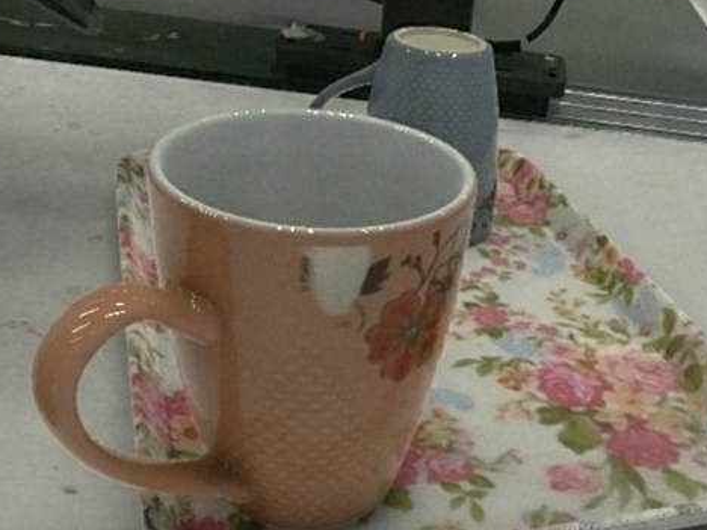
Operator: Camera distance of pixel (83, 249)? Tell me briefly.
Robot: Looks like 42.1 cm.
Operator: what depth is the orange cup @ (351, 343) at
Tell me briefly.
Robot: The depth is 22.1 cm.
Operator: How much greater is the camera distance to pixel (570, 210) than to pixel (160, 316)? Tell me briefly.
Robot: Roughly 23.8 cm.
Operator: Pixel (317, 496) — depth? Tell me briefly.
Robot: Somewhere near 25.3 cm.
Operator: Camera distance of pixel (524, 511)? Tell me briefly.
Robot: I'd estimate 27.7 cm.
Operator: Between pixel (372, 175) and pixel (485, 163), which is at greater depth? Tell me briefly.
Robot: Pixel (485, 163) is deeper.
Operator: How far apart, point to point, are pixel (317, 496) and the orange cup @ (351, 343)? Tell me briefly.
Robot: That's roughly 5.6 cm.
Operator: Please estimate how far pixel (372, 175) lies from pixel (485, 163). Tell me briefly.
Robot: Best guess: 15.6 cm.
